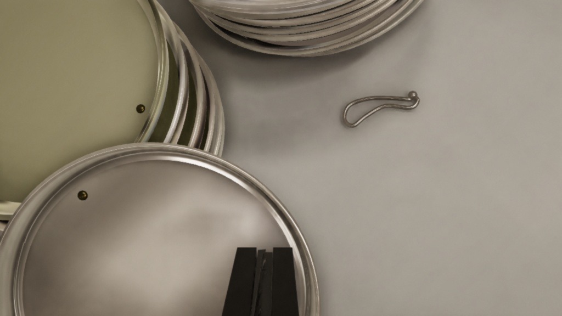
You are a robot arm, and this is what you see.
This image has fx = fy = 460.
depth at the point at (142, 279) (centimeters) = 21
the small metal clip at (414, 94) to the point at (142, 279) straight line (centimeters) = 16
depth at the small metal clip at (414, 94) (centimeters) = 24
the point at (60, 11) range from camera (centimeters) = 24
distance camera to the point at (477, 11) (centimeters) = 25
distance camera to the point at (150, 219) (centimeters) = 21
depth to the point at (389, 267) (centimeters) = 22
